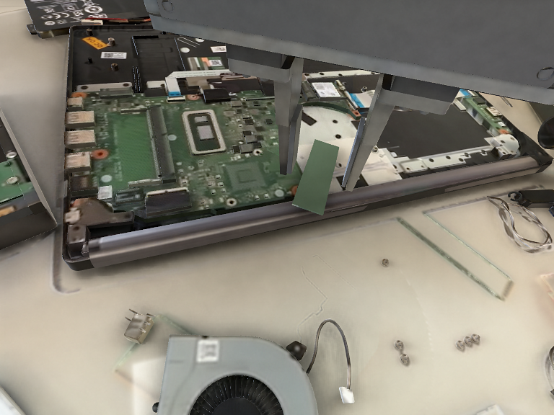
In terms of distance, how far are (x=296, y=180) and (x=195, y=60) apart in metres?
0.16

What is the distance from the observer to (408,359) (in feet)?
0.58

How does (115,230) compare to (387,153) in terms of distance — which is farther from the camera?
(387,153)

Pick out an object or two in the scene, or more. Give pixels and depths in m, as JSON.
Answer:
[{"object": "grey laptop cooling fan", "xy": [274, 389], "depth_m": 0.154}, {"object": "small metal connector", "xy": [139, 333], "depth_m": 0.159}, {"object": "green rectangular plate", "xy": [309, 199], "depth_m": 0.204}]

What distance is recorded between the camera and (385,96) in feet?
0.43

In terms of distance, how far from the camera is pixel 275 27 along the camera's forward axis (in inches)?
4.61

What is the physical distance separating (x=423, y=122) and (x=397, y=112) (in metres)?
0.02

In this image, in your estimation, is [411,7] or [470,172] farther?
[470,172]

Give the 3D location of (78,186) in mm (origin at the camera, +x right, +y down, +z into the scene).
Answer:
(-116, -12, 192)

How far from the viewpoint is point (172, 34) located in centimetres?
32.1

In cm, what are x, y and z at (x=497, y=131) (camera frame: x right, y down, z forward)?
(19.7, -6.8, 29.5)

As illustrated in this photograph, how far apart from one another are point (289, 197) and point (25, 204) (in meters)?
0.15

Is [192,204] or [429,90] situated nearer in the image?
[429,90]

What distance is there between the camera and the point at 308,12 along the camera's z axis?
0.11 m

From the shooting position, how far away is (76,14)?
32.3cm

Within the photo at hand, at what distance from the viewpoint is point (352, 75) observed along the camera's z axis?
0.33m

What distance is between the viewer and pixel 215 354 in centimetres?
15.9

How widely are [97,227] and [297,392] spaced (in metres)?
0.14
